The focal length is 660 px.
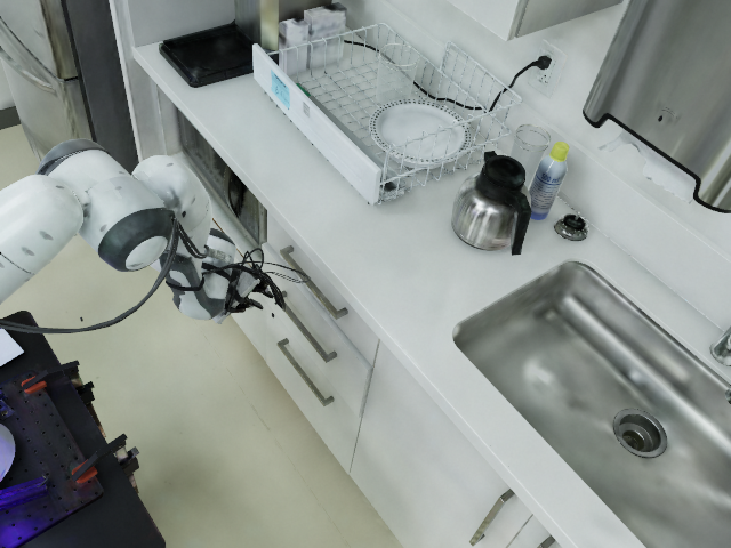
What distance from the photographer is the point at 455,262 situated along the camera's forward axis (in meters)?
1.46

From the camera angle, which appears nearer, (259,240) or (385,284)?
(385,284)

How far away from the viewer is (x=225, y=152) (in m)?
1.62

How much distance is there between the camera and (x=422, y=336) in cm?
131.6

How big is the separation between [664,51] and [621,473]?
2.621ft

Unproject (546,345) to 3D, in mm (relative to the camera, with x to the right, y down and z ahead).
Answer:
(413, 163, 1509)

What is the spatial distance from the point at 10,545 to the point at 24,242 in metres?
0.54

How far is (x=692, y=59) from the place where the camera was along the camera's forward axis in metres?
1.04

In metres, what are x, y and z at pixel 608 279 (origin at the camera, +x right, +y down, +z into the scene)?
(0.544, 0.012, 1.485)

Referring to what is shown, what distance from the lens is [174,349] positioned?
2.21m

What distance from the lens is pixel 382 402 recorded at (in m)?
1.53

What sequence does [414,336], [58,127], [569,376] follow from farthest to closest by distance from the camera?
[58,127]
[569,376]
[414,336]

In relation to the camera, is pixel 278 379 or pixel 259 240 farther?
pixel 278 379

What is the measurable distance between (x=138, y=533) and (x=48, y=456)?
216mm

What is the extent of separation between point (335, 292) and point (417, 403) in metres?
0.31

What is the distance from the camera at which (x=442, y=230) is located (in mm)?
1521

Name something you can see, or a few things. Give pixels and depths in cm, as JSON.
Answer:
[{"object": "bottle", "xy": [555, 172], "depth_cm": 147.1}, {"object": "carafe", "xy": [483, 204], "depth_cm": 141.2}, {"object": "dish rack", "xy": [359, 166], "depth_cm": 147.2}]

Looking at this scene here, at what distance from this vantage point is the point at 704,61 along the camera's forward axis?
1.02 m
